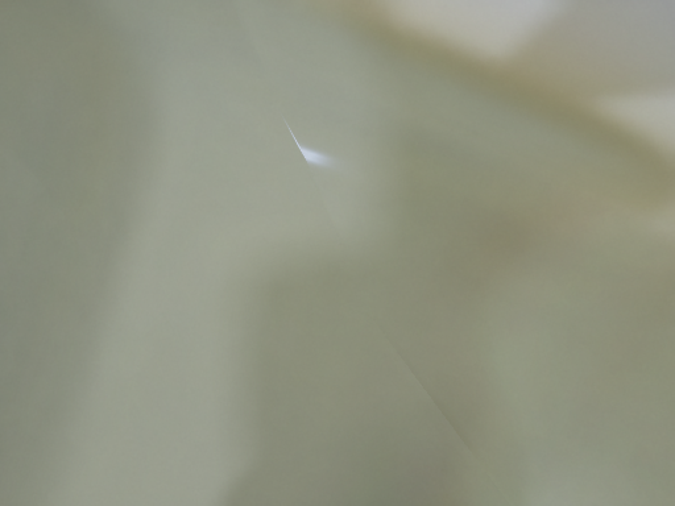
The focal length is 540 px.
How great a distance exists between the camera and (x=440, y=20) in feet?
0.241

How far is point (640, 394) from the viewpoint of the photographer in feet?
0.592

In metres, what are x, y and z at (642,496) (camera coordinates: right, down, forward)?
(0.111, 0.088, 0.196)

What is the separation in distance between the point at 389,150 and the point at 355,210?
0.79 inches

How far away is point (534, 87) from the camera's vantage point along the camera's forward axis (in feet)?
0.275

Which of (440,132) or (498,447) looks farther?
(498,447)

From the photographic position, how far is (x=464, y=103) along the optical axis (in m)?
0.098

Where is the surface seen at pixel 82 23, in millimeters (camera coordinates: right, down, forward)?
(-42, -38, 90)

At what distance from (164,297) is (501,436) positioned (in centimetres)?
11.6

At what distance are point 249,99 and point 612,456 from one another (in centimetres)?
17.0

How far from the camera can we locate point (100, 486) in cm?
14.3

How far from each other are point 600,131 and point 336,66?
1.88 inches

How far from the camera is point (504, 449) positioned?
6.98 inches

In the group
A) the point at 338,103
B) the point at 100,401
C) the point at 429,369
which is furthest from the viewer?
the point at 429,369

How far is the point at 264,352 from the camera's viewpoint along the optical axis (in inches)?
5.87

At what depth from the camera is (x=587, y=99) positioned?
8.2 centimetres

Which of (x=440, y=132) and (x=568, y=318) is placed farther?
(x=568, y=318)

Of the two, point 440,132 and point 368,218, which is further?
point 368,218

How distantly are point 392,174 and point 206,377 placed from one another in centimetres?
7.4

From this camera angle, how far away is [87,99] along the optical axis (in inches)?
4.17

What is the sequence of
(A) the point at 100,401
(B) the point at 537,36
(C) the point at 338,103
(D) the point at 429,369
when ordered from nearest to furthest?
(B) the point at 537,36 < (C) the point at 338,103 < (A) the point at 100,401 < (D) the point at 429,369

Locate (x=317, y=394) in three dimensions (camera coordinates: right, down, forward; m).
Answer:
(-0.006, 0.041, 0.156)
